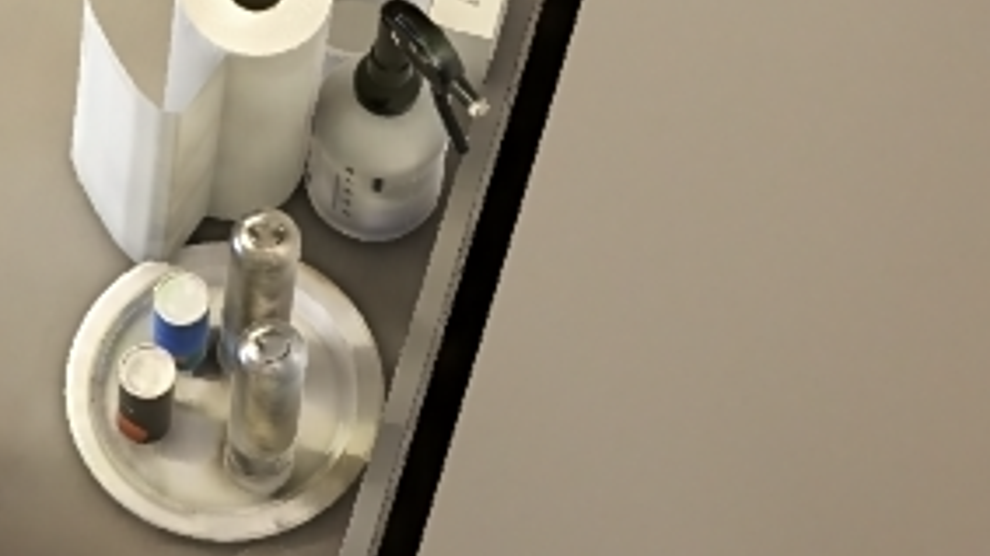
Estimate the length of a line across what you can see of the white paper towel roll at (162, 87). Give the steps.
Physical size ≈ 17.0 cm
Edges: (80, 80), (316, 101)
Apparent size = √((316 - 80)² + (101 - 80)²) = 237 px
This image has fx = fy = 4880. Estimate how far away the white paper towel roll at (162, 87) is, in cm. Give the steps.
Distance from the camera = focal length × physical size / apparent size = 4880 × 17.0 / 237 = 350.0 cm
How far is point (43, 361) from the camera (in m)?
3.571
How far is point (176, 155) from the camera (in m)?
3.430
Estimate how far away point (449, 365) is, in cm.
457.8
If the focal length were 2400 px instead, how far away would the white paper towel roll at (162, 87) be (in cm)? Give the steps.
Distance from the camera = focal length × physical size / apparent size = 2400 × 17.0 / 237 = 172.2 cm
